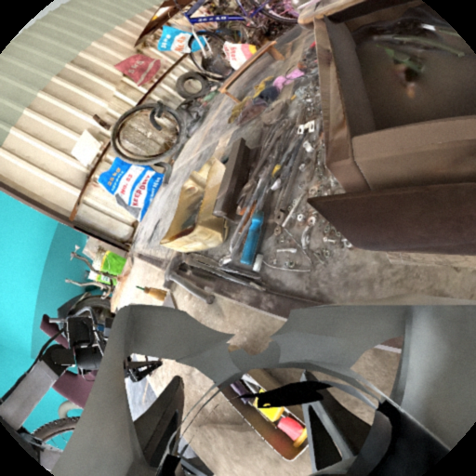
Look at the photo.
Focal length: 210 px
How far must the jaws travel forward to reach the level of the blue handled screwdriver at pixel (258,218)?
0.346 m
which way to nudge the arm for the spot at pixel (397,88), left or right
right
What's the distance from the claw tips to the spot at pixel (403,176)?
0.141 m
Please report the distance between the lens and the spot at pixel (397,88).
0.132 m
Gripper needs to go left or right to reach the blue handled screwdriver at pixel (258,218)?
right
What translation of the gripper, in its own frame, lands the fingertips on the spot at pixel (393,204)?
0.077 m right; 0.097 m up; 0.020 m forward
